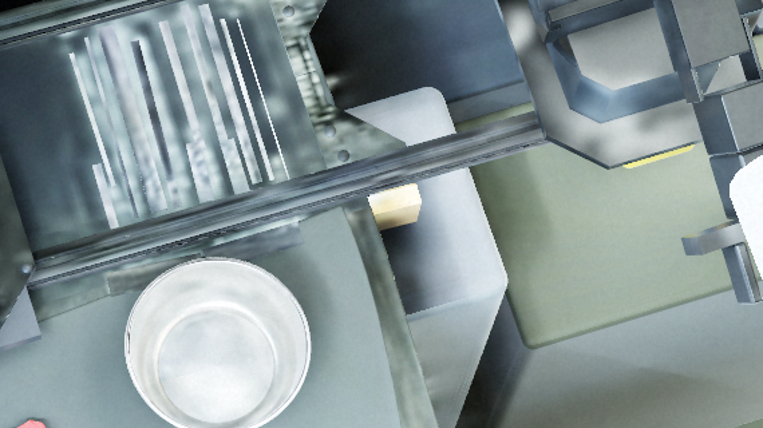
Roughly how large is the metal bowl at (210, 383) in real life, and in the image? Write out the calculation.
Actual span: about 11.9 cm
Opposite edges: (152, 281), (282, 411)
Span in pixels = sqrt((282 - 152)^2 + (411 - 281)^2) = 184 px
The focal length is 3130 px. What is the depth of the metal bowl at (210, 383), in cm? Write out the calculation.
Distance = focal length * actual span / span in pixels = 3130 * 11.9 / 184 = 202.4 cm
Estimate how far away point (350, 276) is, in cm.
207.1
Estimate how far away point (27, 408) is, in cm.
203.3
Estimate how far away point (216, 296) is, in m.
2.057
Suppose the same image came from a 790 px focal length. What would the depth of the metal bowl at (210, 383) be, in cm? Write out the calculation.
Distance = focal length * actual span / span in pixels = 790 * 11.9 / 184 = 51.1 cm
